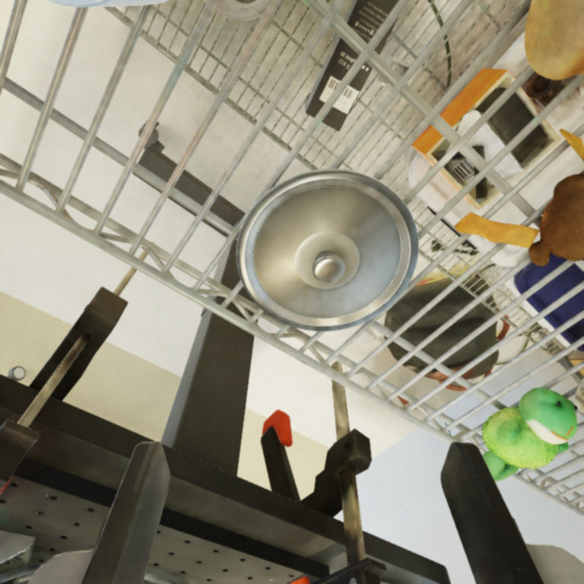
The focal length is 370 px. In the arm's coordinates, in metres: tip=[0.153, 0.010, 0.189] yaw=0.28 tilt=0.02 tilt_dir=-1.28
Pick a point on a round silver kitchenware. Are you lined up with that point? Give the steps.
Round silver kitchenware: at (306, 259)
Where the gripper would land: (299, 278)
Gap right in the picture ≈ 0.003 m
Gap up in the picture ≈ 0.012 m
Picture right, in the arm's axes = (cos(yaw), sin(yaw)) = (cos(0.28), sin(0.28)) = (0.961, 0.276)
Picture up, in the arm's axes = (-sin(yaw), cos(yaw)) = (-0.276, 0.961)
Move = gap right × picture right + gap up × picture up = 0.003 × (0.961, 0.276) + 0.012 × (-0.276, 0.961) = (0.000, 0.012) m
New position = tip + move = (0.153, 0.010) + (0.000, 0.012) = (0.153, 0.022) m
Distance to move = √(0.000² + 0.012²) = 0.012 m
Lined up (within 0.02 m)? 0.012 < 0.02, so yes
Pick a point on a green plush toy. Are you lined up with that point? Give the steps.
Green plush toy: at (524, 429)
Where the gripper would land: (299, 278)
Gap right in the picture ≈ 0.156 m
Gap up in the picture ≈ -0.110 m
Picture right, in the arm's axes = (cos(yaw), sin(yaw)) = (cos(0.28), sin(0.28)) = (0.961, 0.276)
Picture up, in the arm's axes = (-sin(yaw), cos(yaw)) = (-0.276, 0.961)
Move = gap right × picture right + gap up × picture up = 0.156 × (0.961, 0.276) + (-0.110) × (-0.276, 0.961) = (0.180, -0.063) m
New position = tip + move = (0.153, 0.010) + (0.180, -0.063) = (0.333, -0.053) m
Distance to move = √(0.180² + (-0.063)²) = 0.191 m
Lined up (within 0.02 m)? 0.191 ≥ 0.02, so no
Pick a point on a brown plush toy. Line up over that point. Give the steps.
Brown plush toy: at (569, 194)
Where the gripper would land: (299, 278)
Gap right in the picture ≈ 0.125 m
Gap up in the picture ≈ 0.049 m
Picture right, in the arm's axes = (cos(yaw), sin(yaw)) = (cos(0.28), sin(0.28)) = (0.961, 0.276)
Picture up, in the arm's axes = (-sin(yaw), cos(yaw)) = (-0.276, 0.961)
Move = gap right × picture right + gap up × picture up = 0.125 × (0.961, 0.276) + 0.049 × (-0.276, 0.961) = (0.107, 0.082) m
New position = tip + move = (0.153, 0.010) + (0.107, 0.082) = (0.260, 0.092) m
Distance to move = √(0.107² + 0.082²) = 0.135 m
Lined up to begin with (within 0.02 m)? 0.135 ≥ 0.02, so no
